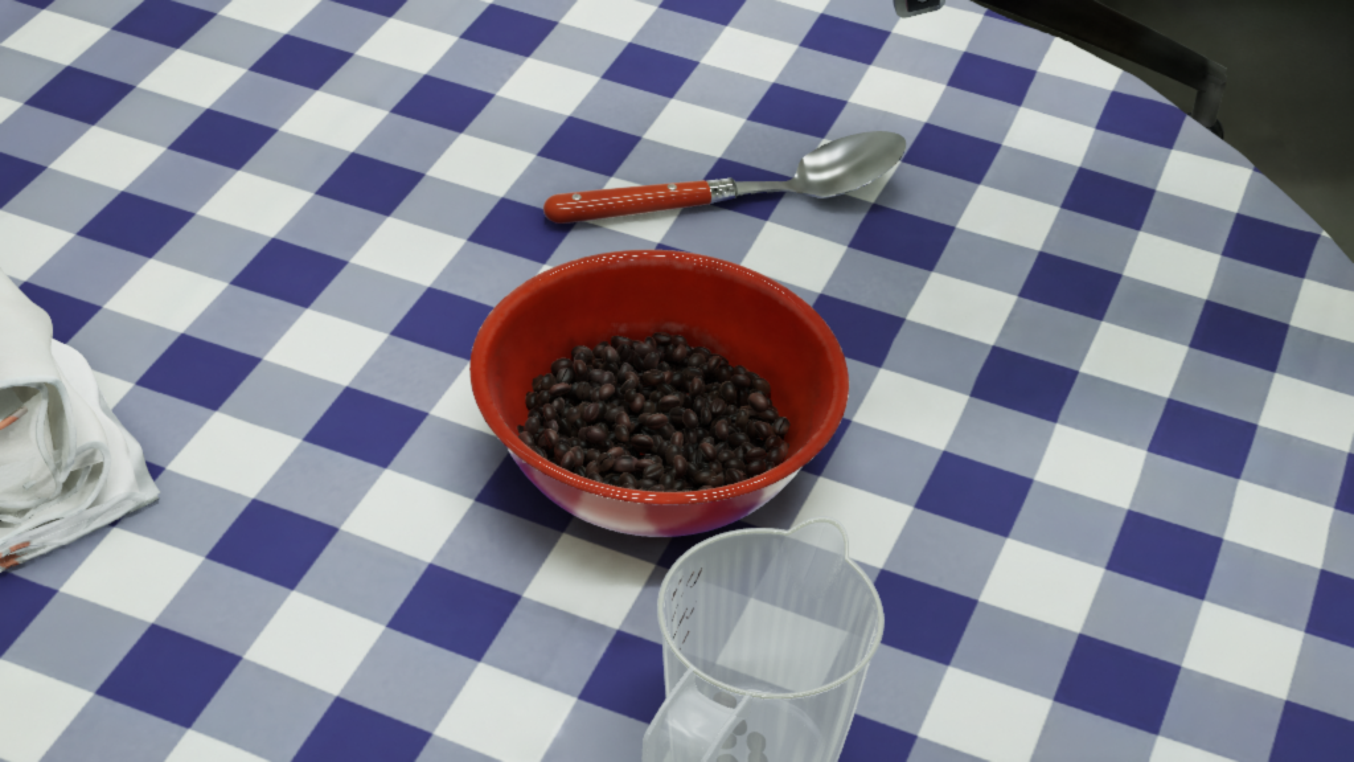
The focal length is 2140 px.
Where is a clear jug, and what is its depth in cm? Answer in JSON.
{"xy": [794, 679], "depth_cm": 85.8}
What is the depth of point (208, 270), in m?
1.044
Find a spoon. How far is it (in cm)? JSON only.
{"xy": [854, 152], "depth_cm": 113.0}
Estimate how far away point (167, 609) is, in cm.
88.2
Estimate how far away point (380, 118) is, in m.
1.147
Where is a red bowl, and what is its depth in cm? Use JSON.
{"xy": [742, 311], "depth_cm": 98.4}
